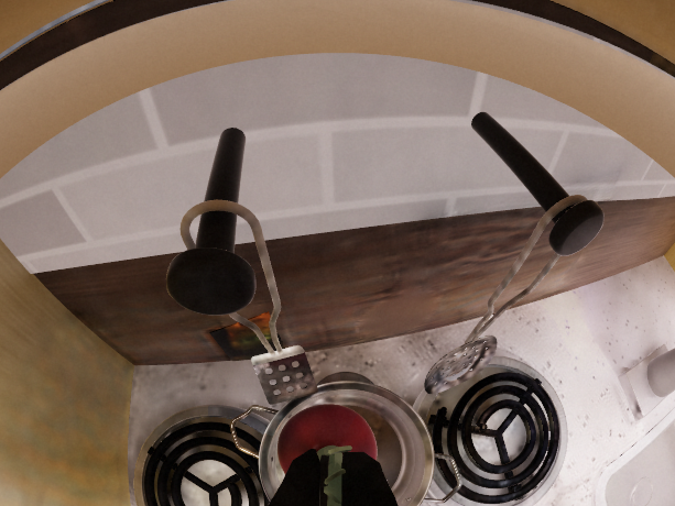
Which is the more distant of pixel (469, 426) and pixel (349, 411)? Pixel (469, 426)
Checking: how far is the silver skimmer at pixel (441, 381) from my camera right now? 161 mm
Camera distance of the silver slotted spatula at pixel (291, 355)? 140 mm
What depth does the camera see pixel (203, 479) at? 168 mm
